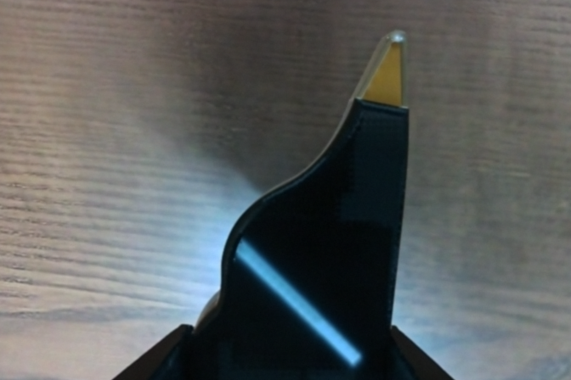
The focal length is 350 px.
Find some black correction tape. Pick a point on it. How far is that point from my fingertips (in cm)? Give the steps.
Where the fingertips would meet: at (285, 344), depth ≈ 9.4 cm
Black correction tape: at (307, 293), depth ≈ 7.5 cm
Forward = object depth - fingertip depth = 7.5 - 9.4 = -1.9 cm
Right of the fingertips ≈ 0.5 cm
Down from the fingertips ≈ -1.8 cm
Distance = sqrt(forward^2 + right^2 + down^2) = sqrt((-1.9)^2 + 0.5^2 + (-1.8)^2) = 2.7 cm
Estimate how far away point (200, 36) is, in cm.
14.7
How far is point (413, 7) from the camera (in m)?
0.14
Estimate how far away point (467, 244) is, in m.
0.17
